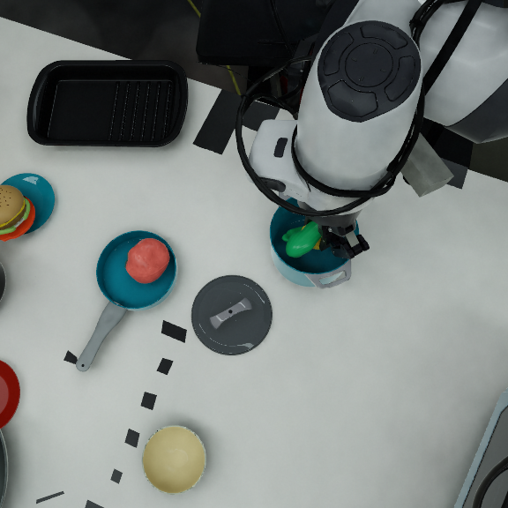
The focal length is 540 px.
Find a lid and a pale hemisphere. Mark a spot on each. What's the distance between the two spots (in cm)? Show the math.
Lid: pixel (247, 317), depth ≈ 73.2 cm
Pale hemisphere: pixel (185, 456), depth ≈ 69.4 cm
Difference in the image plane ≈ 19.2 cm
Depth difference = 73.2 − 69.4 = 3.8 cm
Total distance = √(difference in the image plane² + depth difference²) = √(19.2² + 3.8²) = 19.6 cm
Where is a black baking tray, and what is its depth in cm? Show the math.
Location: (119, 104)
Edges: (28, 103), (187, 103)
Apparent span = 187 − 28 = 159 px
Real span ≈ 25.7 cm
Distance from the camera = focal length × real span ÷ apparent span = 540 × 25.7 ÷ 159 = 87.3 cm
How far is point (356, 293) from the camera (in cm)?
73.8
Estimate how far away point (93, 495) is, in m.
0.69
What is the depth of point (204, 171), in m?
0.82
